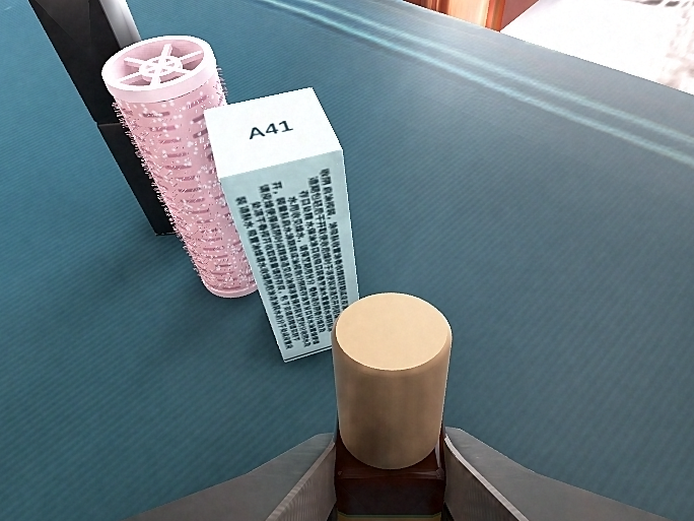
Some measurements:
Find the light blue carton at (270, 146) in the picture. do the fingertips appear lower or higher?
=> The fingertips are lower in the picture.
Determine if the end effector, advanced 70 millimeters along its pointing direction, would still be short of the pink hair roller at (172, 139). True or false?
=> false
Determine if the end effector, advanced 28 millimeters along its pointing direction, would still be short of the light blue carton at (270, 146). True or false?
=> false
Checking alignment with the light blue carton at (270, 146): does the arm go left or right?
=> The light blue carton at (270, 146)? left.
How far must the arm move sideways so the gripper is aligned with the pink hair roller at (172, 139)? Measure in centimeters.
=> Something like 4.9 centimeters to the left.
